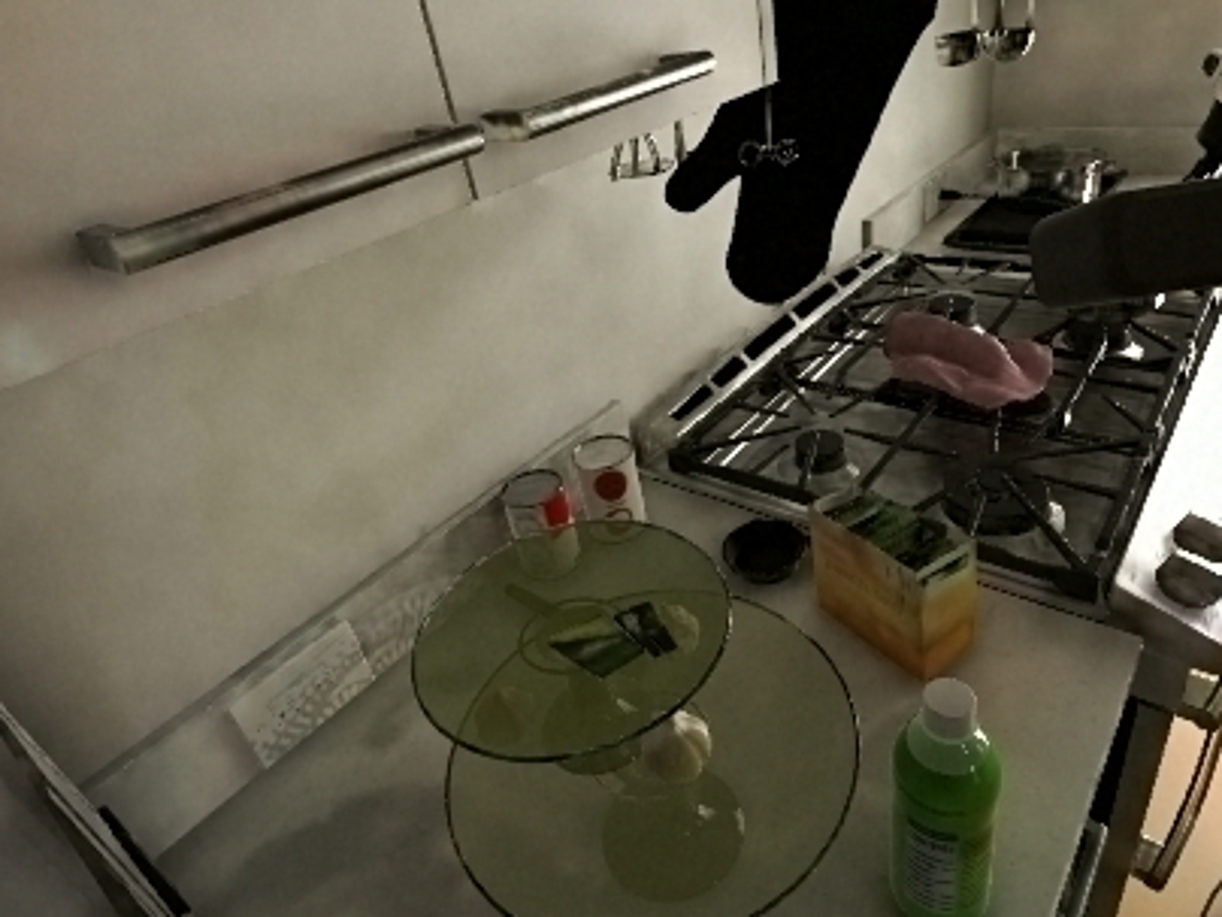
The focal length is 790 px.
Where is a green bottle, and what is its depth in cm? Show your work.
Pixel: (924, 785)
Edge pixels: (890, 820), (994, 820)
Size in the image = 994 − 890 = 104 px
Actual size ≈ 6.6 cm
Depth = focal length × actual size ÷ size in the image = 790 × 6.6 ÷ 104 = 50.1 cm
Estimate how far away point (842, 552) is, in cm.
73.2
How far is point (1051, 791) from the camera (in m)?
0.622
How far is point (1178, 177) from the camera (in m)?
1.799
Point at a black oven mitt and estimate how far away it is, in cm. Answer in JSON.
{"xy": [845, 31], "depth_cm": 66.1}
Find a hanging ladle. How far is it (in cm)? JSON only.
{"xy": [960, 52], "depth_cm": 124.2}
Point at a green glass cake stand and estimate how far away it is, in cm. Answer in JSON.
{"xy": [470, 676], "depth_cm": 52.7}
